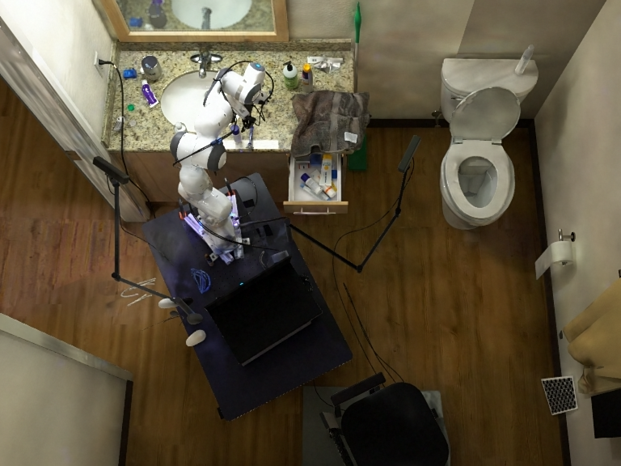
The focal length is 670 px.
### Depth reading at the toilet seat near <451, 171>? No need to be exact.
3.6 meters.

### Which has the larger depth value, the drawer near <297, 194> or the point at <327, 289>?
It would be the point at <327, 289>.

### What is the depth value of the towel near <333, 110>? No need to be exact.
Somewhere near 3.2 meters.

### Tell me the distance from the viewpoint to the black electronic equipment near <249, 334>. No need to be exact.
The depth is 2.9 meters.

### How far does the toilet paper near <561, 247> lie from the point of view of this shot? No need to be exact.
3.3 meters, roughly.

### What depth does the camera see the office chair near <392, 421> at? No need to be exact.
Somewhere near 3.1 meters.

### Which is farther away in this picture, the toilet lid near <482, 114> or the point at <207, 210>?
Farther: the toilet lid near <482, 114>

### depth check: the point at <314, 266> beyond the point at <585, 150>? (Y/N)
Y

